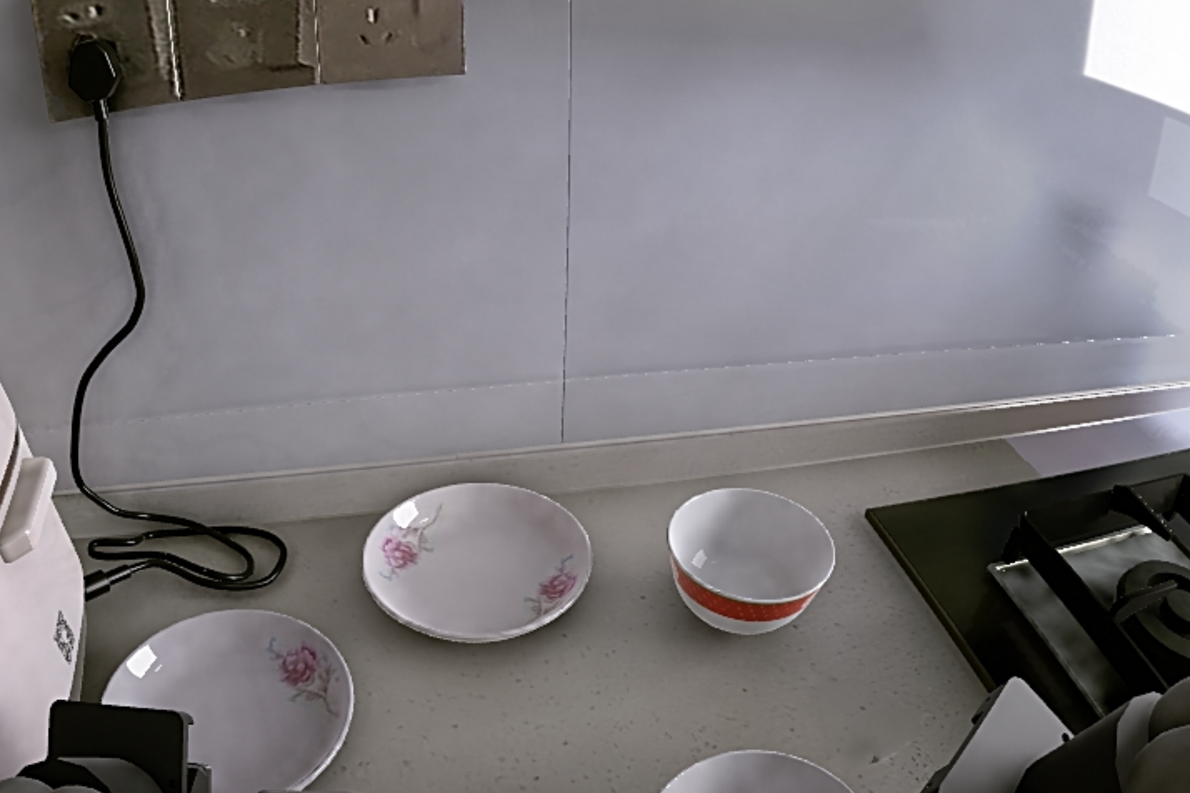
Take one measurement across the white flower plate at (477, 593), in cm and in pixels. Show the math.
True size: about 15.1 cm
Edges: (362, 563), (591, 563)
Size in pixels = 591 - 362 = 229 px
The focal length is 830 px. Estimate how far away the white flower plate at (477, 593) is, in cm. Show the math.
Distance from the camera = focal length * true size / size in pixels = 830 * 15.1 / 229 = 54.7 cm
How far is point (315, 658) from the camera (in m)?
0.478
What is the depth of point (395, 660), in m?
0.497
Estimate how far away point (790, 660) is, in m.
0.481
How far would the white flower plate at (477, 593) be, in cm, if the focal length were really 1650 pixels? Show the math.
Distance from the camera = focal length * true size / size in pixels = 1650 * 15.1 / 229 = 108.8 cm
